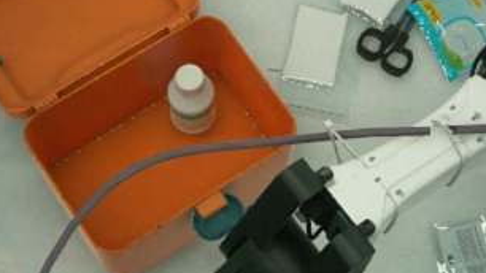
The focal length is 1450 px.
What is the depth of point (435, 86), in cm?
151.6
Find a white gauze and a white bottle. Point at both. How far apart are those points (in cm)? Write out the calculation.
White gauze: pixel (329, 94), depth ≈ 149.8 cm
White bottle: pixel (185, 110), depth ≈ 141.0 cm
Difference across the image ≈ 13.6 cm
Depth difference = 149.8 − 141.0 = 8.8 cm
Distance = √(difference across the image² + depth difference²) = √(13.6² + 8.8²) = 16.2 cm
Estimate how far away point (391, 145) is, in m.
1.122
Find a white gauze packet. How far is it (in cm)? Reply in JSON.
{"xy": [386, 0], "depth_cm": 153.6}
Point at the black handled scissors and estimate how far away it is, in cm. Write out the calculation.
Location: (385, 53)
Edges: (357, 40), (404, 44)
Apparent size = √((404 − 357)² + (44 − 40)²) = 47 px
Physical size ≈ 5.0 cm
Distance = focal length × physical size / apparent size = 1450 × 5.0 / 47 = 154.3 cm
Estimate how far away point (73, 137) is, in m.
1.422
